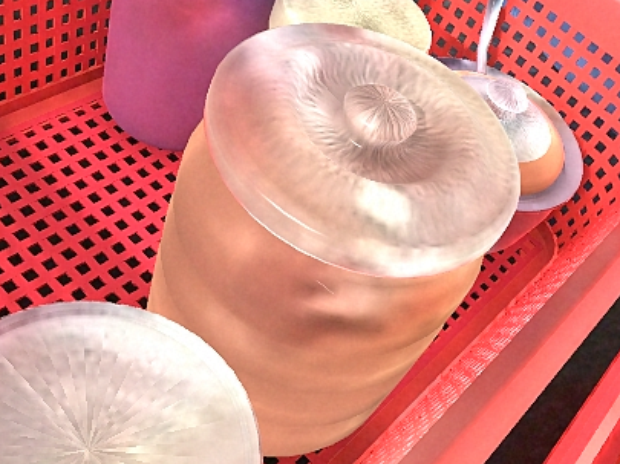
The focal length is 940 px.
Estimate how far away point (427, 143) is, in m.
0.23
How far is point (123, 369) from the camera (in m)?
0.21
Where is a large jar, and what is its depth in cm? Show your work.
Pixel: (311, 296)
Edge pixels: (190, 139), (443, 326)
Size in pixels = sqrt((443 - 190)**2 + (326 - 139)**2) = 315 px
Physical size ~ 7.7 cm
Depth = focal length * physical size / size in pixels = 940 * 7.7 / 315 = 23.0 cm
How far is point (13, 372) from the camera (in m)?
0.20
